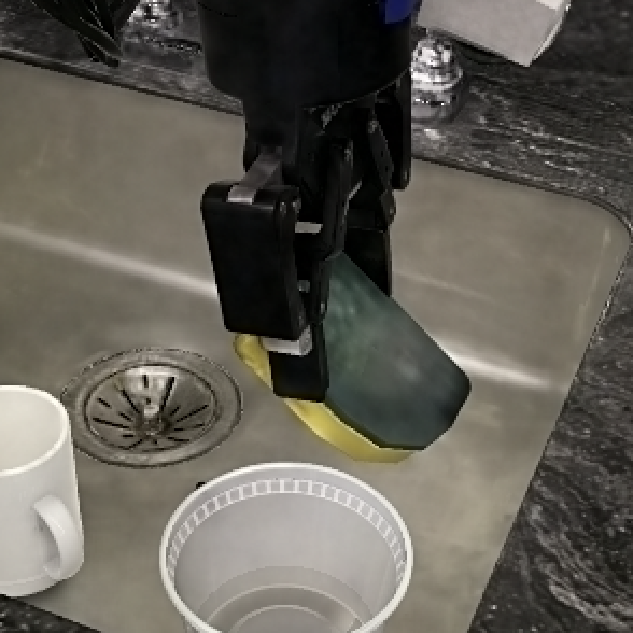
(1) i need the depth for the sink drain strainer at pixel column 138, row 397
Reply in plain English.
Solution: Maybe 81.0 cm.
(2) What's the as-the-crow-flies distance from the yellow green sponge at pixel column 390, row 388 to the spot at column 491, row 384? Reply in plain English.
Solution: Straight line: 30.2 cm.
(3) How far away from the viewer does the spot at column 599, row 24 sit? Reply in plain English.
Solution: I'd say 78.7 cm.
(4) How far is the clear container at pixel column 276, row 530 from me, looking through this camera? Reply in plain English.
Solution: I'd say 63.9 cm.
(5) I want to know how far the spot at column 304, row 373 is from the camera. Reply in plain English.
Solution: It's about 47.3 cm away.
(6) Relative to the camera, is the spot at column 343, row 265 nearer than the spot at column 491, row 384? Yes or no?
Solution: yes
